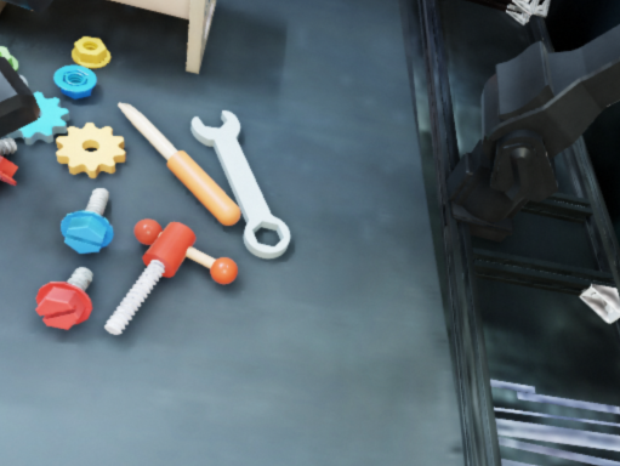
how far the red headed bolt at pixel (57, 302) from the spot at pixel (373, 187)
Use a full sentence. The actual distance between the red headed bolt at pixel (57, 302) and the spot at pixel (373, 187) is close to 11.6in.
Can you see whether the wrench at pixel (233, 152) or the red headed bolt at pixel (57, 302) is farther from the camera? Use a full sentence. Checking the wrench at pixel (233, 152) against the red headed bolt at pixel (57, 302), the farther from the camera turns out to be the wrench.
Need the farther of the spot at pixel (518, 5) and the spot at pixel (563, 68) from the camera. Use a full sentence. Ranking the spot at pixel (518, 5) and the spot at pixel (563, 68) by depth, the farther comes out as the spot at pixel (518, 5).
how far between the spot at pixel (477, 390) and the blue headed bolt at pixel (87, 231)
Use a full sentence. The blue headed bolt at pixel (87, 231) lies at a distance from the spot at pixel (477, 390) of about 12.3in.
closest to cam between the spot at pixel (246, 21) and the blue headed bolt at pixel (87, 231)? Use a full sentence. For the spot at pixel (246, 21) versus the blue headed bolt at pixel (87, 231), closer to the camera is the blue headed bolt at pixel (87, 231).
